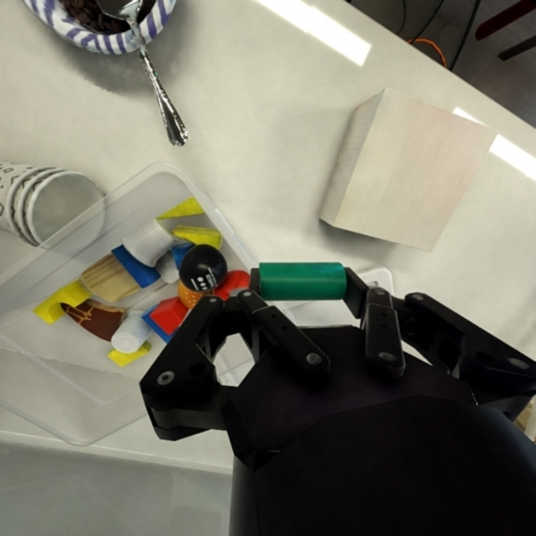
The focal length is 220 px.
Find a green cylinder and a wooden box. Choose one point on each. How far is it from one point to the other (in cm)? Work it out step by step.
Green cylinder: at (299, 285), depth ~ 14.9 cm
Wooden box: at (419, 189), depth ~ 23.4 cm
Offset across the image ~ 17.2 cm
Depth offset = 23.4 - 14.9 = 8.5 cm
Distance = sqrt(offset across the image**2 + depth offset**2) = sqrt(17.2**2 + 8.5**2) = 19.2 cm
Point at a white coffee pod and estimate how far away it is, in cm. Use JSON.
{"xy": [139, 244], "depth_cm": 25.2}
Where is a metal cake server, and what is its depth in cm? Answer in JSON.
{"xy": [172, 116], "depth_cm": 19.4}
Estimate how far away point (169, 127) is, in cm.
19.6
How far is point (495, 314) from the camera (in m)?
0.389
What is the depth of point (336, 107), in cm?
25.4
